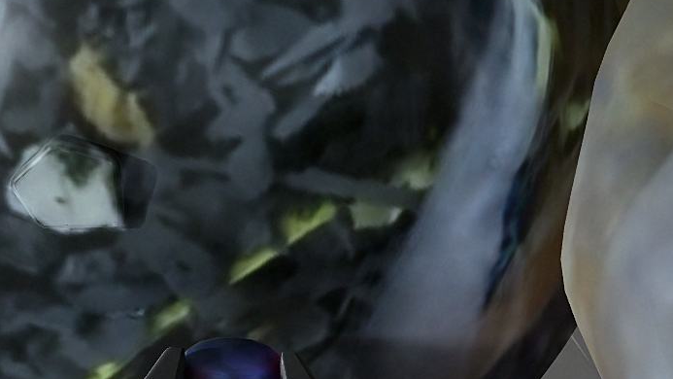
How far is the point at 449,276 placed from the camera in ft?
0.45

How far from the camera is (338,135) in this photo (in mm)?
103

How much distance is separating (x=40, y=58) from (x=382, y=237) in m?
0.07

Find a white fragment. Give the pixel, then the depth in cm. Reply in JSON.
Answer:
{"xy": [69, 165], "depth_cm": 9.0}

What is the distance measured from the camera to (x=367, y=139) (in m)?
0.11

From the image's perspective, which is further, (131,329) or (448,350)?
(448,350)

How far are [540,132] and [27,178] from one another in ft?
0.34

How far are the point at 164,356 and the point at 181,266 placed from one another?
17 millimetres

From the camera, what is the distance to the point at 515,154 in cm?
12.7

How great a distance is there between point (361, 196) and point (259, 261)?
0.02 m

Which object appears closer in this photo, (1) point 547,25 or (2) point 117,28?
(2) point 117,28

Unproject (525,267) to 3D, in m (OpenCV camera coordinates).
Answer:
(0.044, 0.018, 0.149)

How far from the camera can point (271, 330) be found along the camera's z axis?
0.13 metres

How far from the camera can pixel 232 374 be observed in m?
0.10

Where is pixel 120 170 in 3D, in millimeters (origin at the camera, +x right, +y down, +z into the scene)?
(-37, -3, 94)

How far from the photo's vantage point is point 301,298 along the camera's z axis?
0.12 metres

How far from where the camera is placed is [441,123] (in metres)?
0.12

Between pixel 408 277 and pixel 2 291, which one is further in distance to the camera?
pixel 408 277
